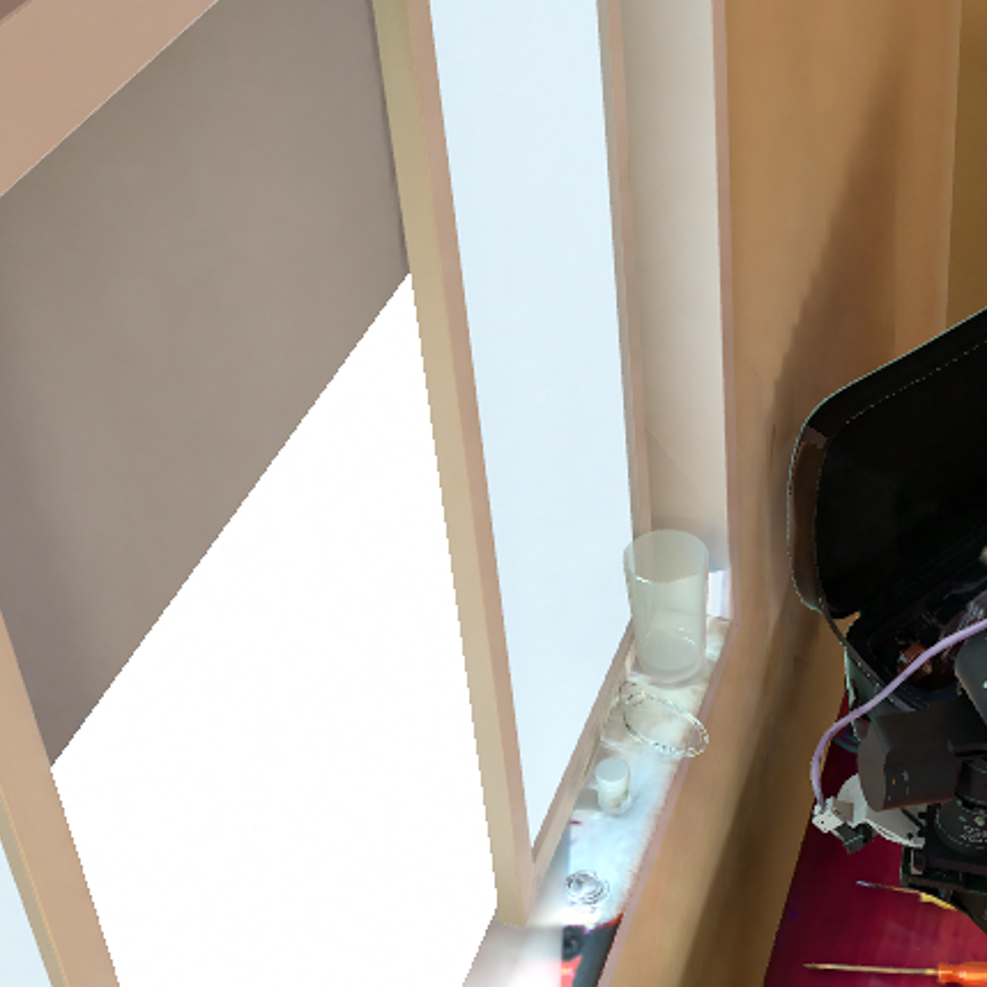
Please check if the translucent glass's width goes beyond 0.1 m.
no
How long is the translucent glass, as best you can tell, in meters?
about 0.13 m
